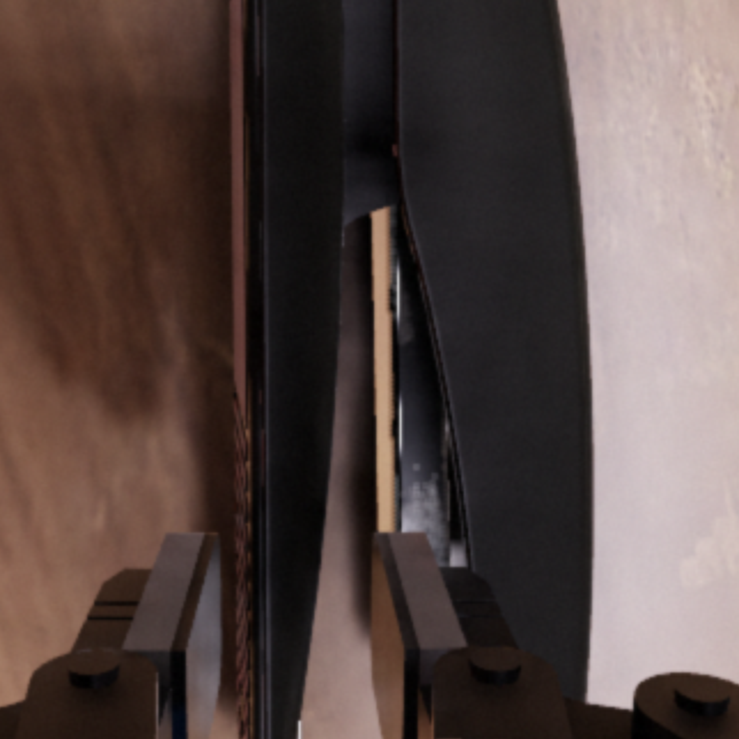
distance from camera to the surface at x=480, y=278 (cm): 15.8
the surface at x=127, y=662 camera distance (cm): 11.3
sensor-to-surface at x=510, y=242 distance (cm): 15.8
